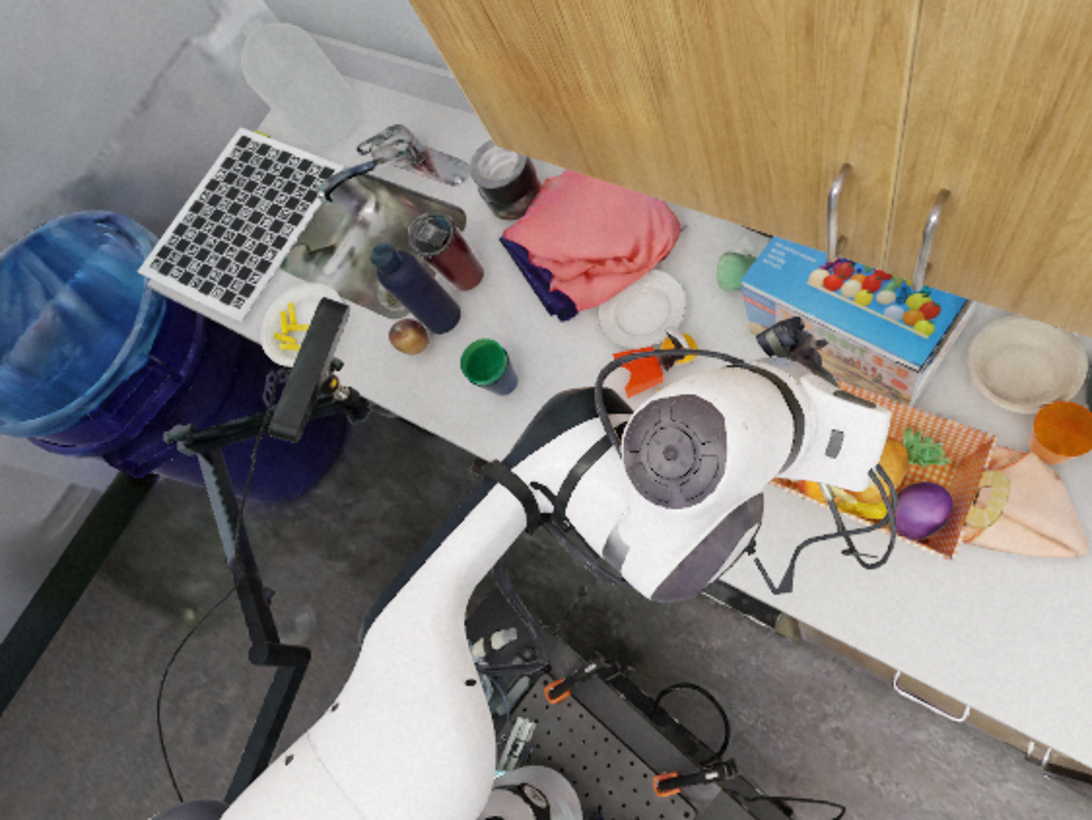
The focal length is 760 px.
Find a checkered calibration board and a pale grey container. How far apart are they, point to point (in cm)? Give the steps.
Checkered calibration board: at (241, 203), depth ≈ 163.7 cm
Pale grey container: at (276, 67), depth ≈ 147.0 cm
Difference in the image plane ≈ 26.4 cm
Depth difference = 163.7 - 147.0 = 16.7 cm
Straight-line distance = sqrt(difference in the image plane^2 + depth difference^2) = sqrt(26.4^2 + 16.7^2) = 31.2 cm
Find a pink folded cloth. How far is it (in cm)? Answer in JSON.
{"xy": [605, 247], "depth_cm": 132.0}
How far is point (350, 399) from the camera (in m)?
0.98
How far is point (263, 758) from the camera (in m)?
0.94
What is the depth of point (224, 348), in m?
1.91
